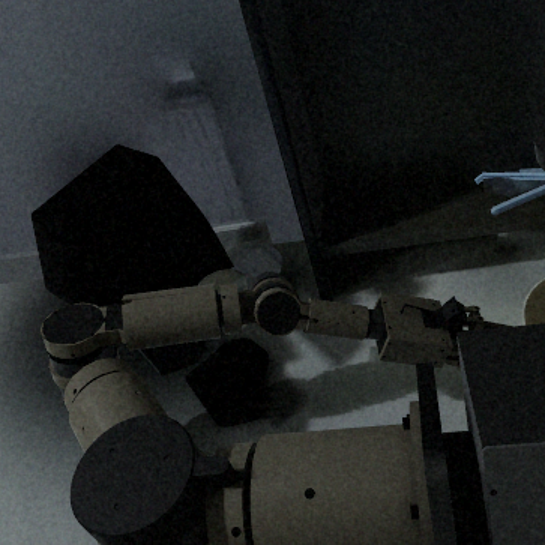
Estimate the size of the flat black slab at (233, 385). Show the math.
Physical size: about 12.8 cm
Edge pixels: (204, 407), (270, 360)
Size in pixels = sqrt((270 - 204)^2 + (407 - 360)^2) = 81 px
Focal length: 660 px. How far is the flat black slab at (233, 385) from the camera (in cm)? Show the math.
Depth = focal length * physical size / size in pixels = 660 * 12.8 / 81 = 104.3 cm
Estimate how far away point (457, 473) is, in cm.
50.4
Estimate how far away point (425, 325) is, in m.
0.802
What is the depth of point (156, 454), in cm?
54.5
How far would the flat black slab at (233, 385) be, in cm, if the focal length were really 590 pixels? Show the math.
Depth = focal length * physical size / size in pixels = 590 * 12.8 / 81 = 93.2 cm
